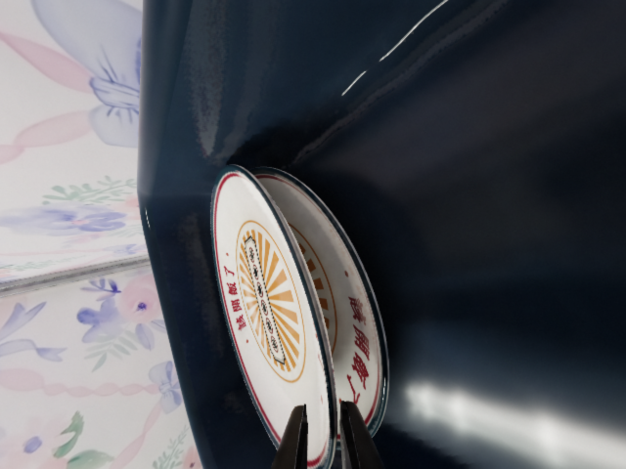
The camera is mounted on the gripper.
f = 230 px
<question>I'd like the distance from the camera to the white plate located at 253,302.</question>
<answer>roughly 17.9 centimetres</answer>
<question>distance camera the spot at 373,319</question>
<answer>roughly 9.0 centimetres</answer>
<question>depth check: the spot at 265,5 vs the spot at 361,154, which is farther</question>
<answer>the spot at 361,154</answer>
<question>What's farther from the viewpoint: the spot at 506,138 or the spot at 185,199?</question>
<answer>the spot at 185,199</answer>
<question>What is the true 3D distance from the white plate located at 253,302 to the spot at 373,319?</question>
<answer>roughly 11.6 centimetres</answer>
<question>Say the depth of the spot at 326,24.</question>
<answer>roughly 7.3 centimetres</answer>
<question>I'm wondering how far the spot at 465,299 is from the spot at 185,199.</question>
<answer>roughly 22.1 centimetres</answer>
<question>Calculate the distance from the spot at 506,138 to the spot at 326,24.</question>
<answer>roughly 6.5 centimetres</answer>
